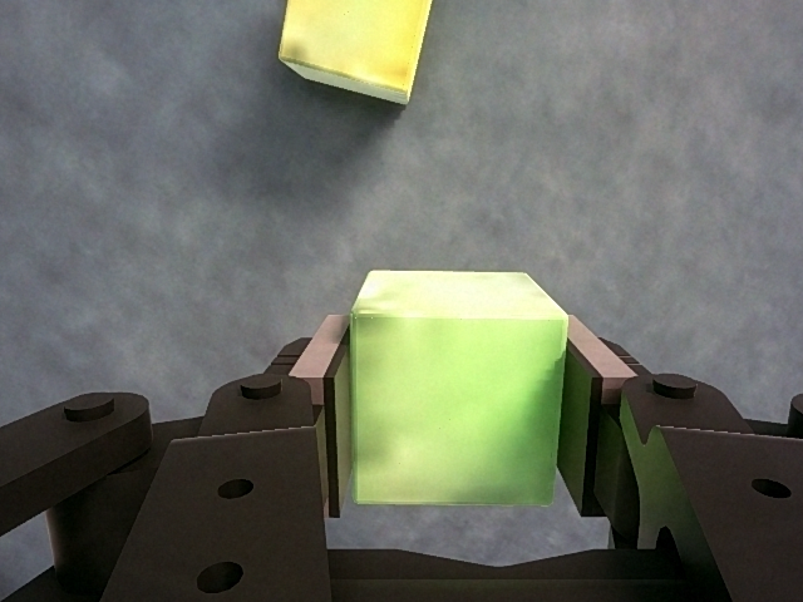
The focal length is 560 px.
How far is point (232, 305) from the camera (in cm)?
19.5
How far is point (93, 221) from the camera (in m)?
0.19
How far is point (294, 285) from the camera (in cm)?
19.4
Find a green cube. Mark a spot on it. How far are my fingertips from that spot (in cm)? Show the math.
Where the fingertips would meet: at (450, 371), depth ~ 10.9 cm
Green cube: at (498, 336), depth ~ 8.9 cm
Forward = object depth - fingertip depth = 8.9 - 10.9 = -2.0 cm
Right of the fingertips ~ 0.7 cm
Down from the fingertips ~ -0.8 cm
Total distance = sqrt(forward**2 + right**2 + down**2) = sqrt((-2.0)**2 + 0.7**2 + (-0.8)**2) = 2.3 cm
